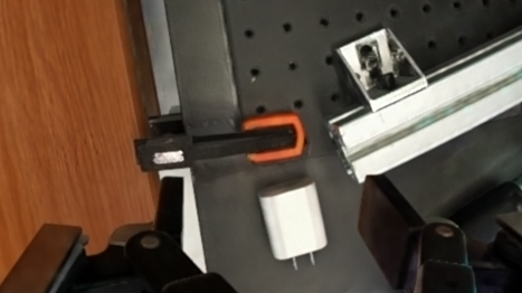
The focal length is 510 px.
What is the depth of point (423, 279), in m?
0.10
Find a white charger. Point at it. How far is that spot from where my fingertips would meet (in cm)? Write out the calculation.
Where the fingertips would meet: pixel (270, 195), depth ~ 16.8 cm
White charger: pixel (293, 224), depth ~ 33.0 cm
Forward = object depth - fingertip depth = 33.0 - 16.8 = 16.2 cm
Right of the fingertips ~ 4.1 cm
Down from the fingertips ~ 4.8 cm
Distance = sqrt(forward**2 + right**2 + down**2) = sqrt(16.2**2 + 4.1**2 + 4.8**2) = 17.4 cm
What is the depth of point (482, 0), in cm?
32.8
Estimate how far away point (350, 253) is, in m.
0.36
